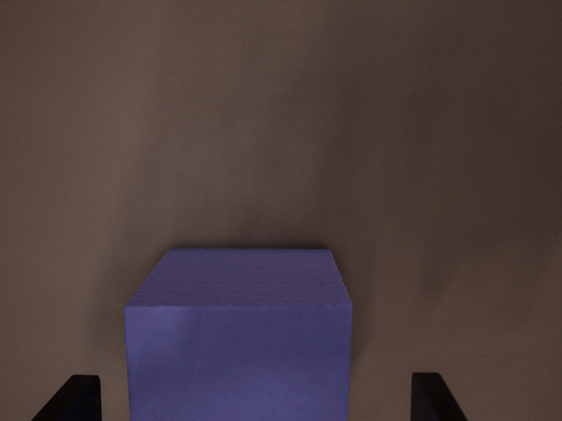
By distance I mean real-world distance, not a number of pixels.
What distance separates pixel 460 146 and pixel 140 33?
120 millimetres

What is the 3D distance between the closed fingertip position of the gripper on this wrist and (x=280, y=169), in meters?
0.08

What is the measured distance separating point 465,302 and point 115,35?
0.527 ft

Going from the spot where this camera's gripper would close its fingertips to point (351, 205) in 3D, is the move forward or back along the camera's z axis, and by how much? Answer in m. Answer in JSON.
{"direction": "forward", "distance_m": 0.033}

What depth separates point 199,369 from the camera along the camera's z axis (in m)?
0.14

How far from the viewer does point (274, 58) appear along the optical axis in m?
0.18

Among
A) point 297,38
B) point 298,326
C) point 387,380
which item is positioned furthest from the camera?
point 387,380

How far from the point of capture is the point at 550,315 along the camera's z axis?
7.90 inches

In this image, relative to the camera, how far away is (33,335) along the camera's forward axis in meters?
0.20

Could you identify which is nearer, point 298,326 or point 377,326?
point 298,326

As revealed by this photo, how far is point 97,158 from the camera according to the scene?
0.624 feet

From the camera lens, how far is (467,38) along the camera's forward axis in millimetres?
184

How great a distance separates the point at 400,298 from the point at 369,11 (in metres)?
0.10

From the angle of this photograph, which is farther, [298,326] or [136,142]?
[136,142]

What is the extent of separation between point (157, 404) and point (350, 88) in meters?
0.12

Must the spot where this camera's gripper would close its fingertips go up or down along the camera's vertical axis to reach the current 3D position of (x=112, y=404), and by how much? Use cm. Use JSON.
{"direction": "down", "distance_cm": 2.1}

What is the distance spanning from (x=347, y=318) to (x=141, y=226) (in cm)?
9.2

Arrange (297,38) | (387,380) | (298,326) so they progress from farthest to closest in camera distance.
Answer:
(387,380), (297,38), (298,326)

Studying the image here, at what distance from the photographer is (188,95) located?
7.35 inches

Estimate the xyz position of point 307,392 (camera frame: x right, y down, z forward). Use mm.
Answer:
(7, 49, 142)

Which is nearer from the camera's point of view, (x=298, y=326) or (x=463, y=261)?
(x=298, y=326)

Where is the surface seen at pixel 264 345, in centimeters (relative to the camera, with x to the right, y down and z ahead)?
(-0.4, 3.6, 13.9)

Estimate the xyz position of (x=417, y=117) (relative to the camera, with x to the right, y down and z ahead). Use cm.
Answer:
(4.9, -3.3, 18.8)

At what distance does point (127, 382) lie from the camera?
0.20 metres

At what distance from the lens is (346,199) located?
0.633 ft

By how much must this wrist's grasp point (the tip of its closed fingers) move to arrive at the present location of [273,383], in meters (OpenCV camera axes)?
(0.004, -0.008, -0.019)
